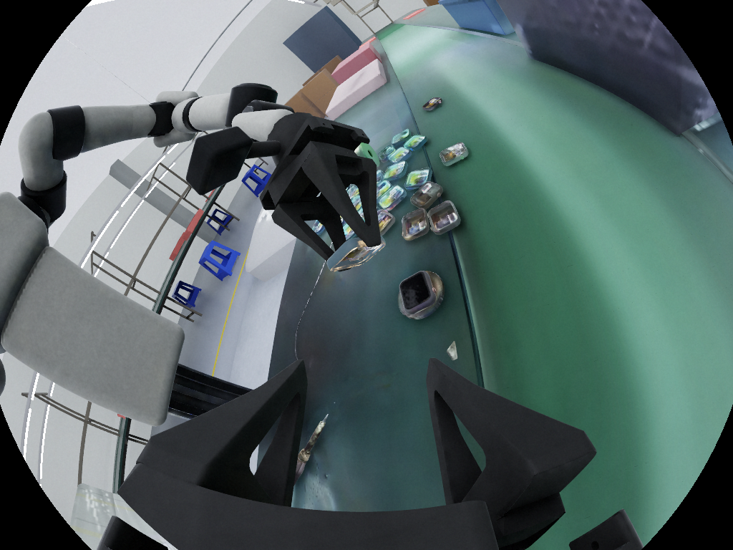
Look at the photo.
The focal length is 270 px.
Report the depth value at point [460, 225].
303 mm
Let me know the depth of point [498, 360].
203 mm
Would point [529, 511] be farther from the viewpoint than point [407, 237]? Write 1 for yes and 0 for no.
0
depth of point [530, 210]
248 mm
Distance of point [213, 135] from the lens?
142 mm
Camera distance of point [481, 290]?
247 mm
